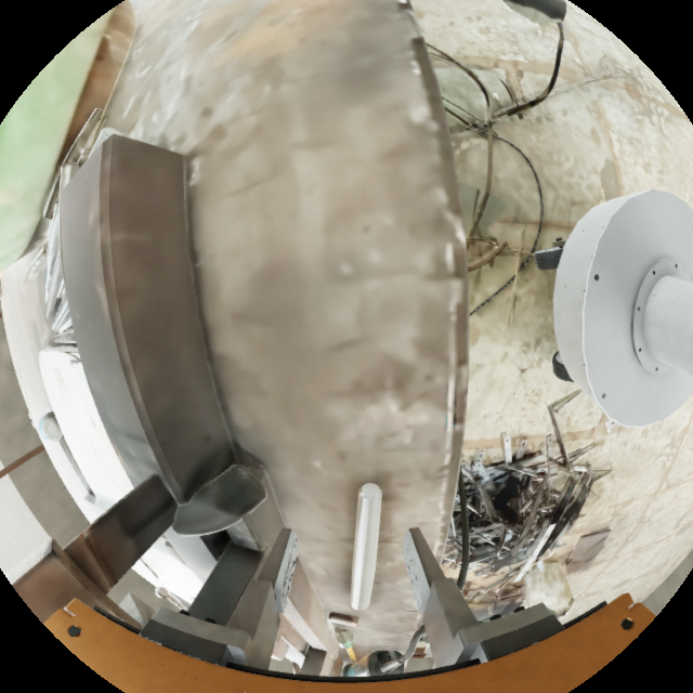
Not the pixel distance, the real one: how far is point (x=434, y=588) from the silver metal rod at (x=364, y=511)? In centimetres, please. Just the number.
5.9
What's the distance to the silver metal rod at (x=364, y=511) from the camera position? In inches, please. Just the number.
4.8
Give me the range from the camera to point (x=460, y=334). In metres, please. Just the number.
0.100
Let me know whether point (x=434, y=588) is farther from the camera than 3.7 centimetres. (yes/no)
yes
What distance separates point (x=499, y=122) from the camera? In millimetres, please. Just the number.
568
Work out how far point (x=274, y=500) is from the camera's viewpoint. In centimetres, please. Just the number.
15.0
